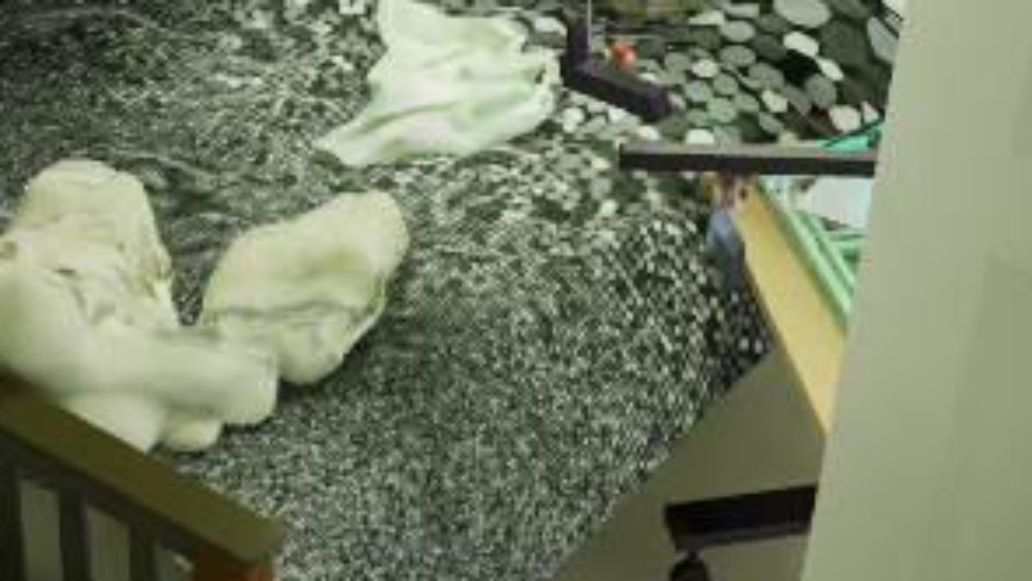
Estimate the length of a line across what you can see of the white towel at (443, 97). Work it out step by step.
True size ≈ 24.3 cm
Endpoints: (367, 82), (544, 118)
Apparent size = √((544 - 367)² + (118 - 82)²) = 181 px
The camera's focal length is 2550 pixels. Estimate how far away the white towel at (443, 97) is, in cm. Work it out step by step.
Depth = focal length · true size / apparent size = 2550 · 24.3 / 181 = 342.3 cm
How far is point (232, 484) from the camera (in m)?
2.824
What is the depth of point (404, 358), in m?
3.019
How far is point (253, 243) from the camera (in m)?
3.046
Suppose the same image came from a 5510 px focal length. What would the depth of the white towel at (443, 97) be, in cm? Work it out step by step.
Depth = focal length · true size / apparent size = 5510 · 24.3 / 181 = 739.7 cm
